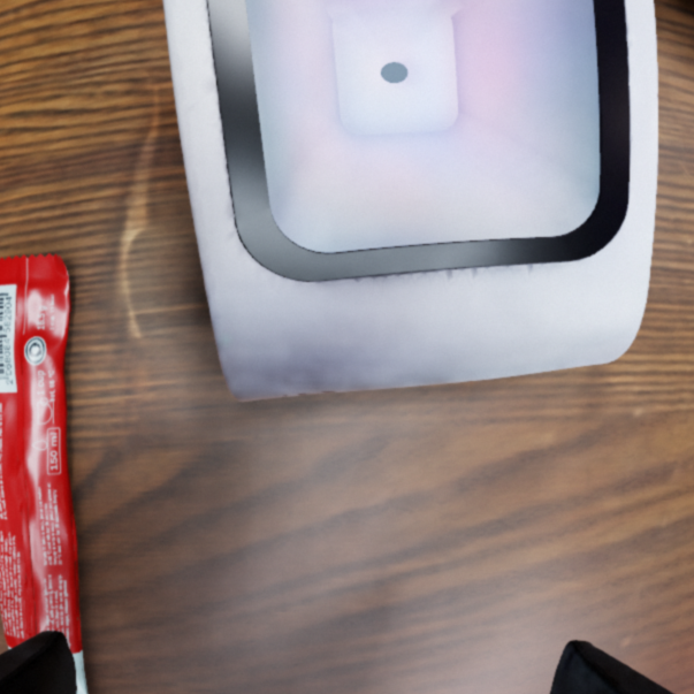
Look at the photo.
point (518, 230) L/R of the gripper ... right
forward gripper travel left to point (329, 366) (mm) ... 39
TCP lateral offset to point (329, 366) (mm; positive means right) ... +5
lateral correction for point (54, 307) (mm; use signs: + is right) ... -72
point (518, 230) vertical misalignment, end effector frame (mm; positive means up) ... +70
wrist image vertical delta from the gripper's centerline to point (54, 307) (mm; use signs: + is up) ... +50
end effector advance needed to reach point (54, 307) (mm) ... 89
